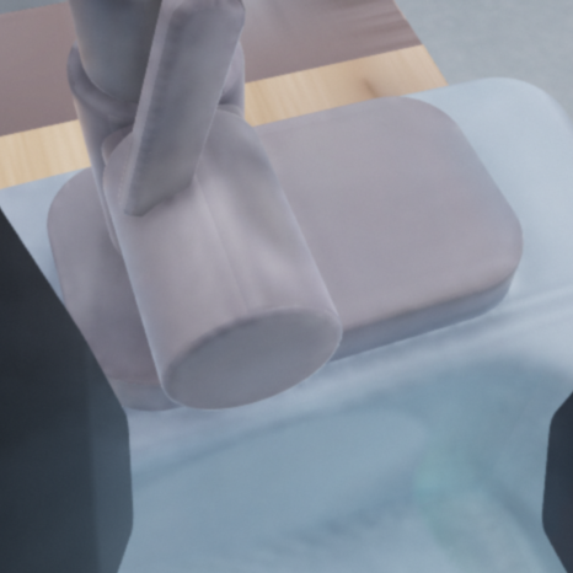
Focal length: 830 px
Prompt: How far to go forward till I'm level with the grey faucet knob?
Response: 3.6 centimeters.

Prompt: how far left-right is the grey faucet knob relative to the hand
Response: Left by 1.3 centimeters.

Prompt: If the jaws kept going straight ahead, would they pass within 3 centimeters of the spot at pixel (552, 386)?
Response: No.

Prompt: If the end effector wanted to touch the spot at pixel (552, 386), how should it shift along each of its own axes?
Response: Right by 4.7 centimeters, down by 2.3 centimeters and forward by 8.0 centimeters.

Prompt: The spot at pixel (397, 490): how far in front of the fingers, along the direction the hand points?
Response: 10.0 centimeters.

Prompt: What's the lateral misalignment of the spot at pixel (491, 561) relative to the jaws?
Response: Right by 4.2 centimeters.

